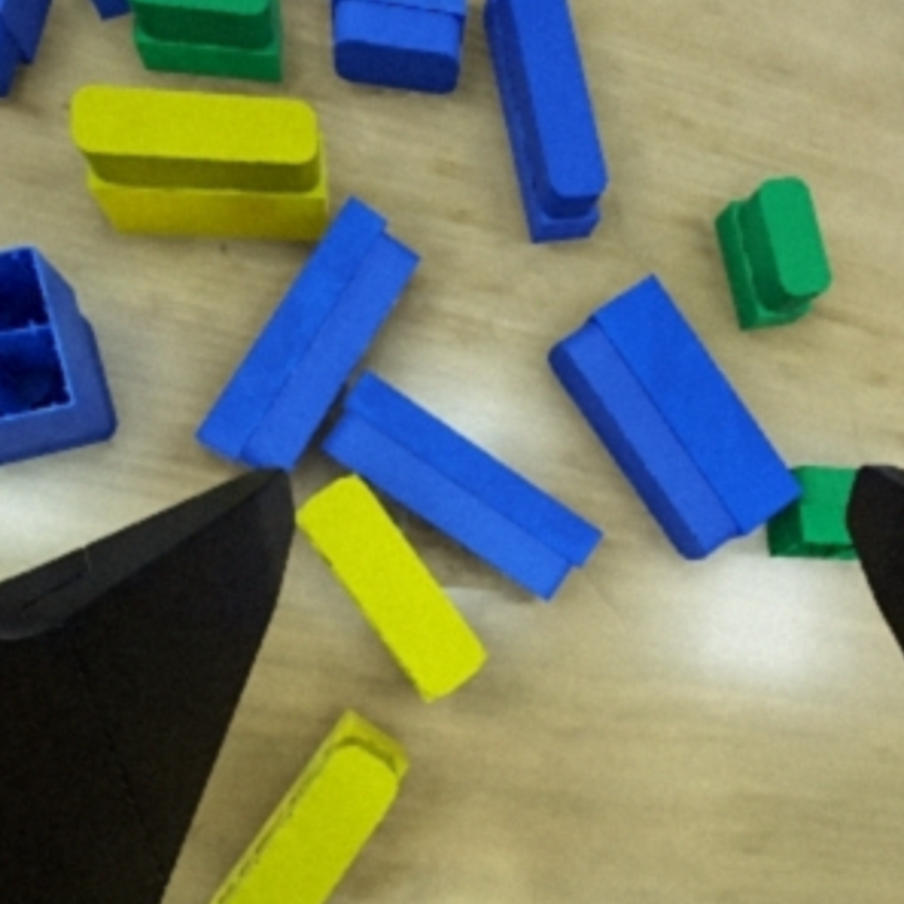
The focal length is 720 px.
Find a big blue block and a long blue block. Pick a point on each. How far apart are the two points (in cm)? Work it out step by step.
Big blue block: pixel (701, 467), depth ≈ 33.5 cm
Long blue block: pixel (400, 442), depth ≈ 31.1 cm
Difference in the image plane ≈ 13.7 cm
Depth difference = 33.5 - 31.1 = 2.4 cm
Straight-line distance = √(difference in the image plane² + depth difference²) = √(13.7² + 2.4²) = 13.9 cm
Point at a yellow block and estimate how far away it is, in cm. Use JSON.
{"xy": [315, 817], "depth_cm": 26.1}
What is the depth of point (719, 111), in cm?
39.7
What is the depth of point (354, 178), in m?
0.354
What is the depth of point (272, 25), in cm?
32.8
